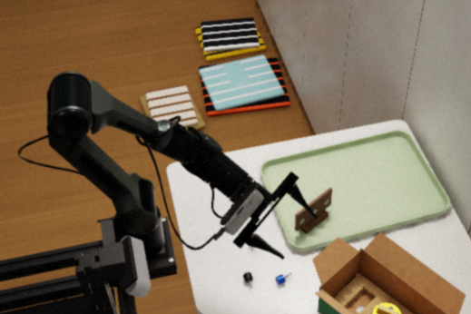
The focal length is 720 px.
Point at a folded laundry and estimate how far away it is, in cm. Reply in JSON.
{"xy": [245, 102], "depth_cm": 286.8}
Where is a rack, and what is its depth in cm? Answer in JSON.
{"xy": [300, 222], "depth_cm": 152.7}
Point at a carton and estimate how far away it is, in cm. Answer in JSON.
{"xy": [411, 288], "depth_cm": 136.7}
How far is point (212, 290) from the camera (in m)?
1.459
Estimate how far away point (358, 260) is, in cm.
143.9
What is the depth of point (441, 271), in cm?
149.5
